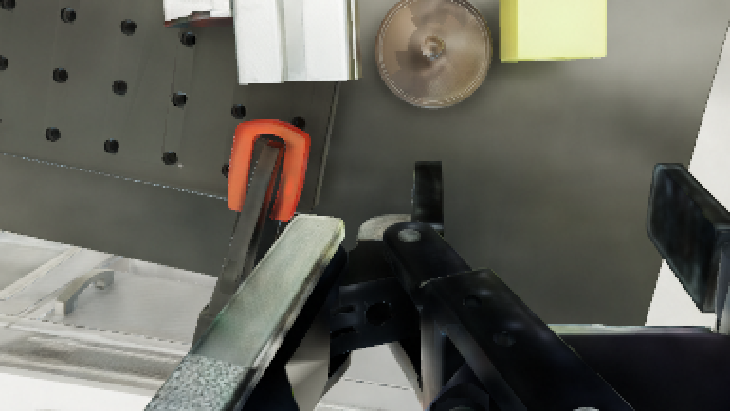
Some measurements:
What advance is still needed to bring the fingertips level with the yellow block seen at 539,27 in centimetres? Round it. Format: JSON
Answer: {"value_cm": 5}
What advance is still needed to bring the fingertips level with the brown round lid seen at 456,48 in centimetres? Round it. Format: JSON
Answer: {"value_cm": 10}
What advance is still needed to bring the fingertips level with point 573,260 in centimetres? Round it. Format: JSON
Answer: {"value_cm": 8}
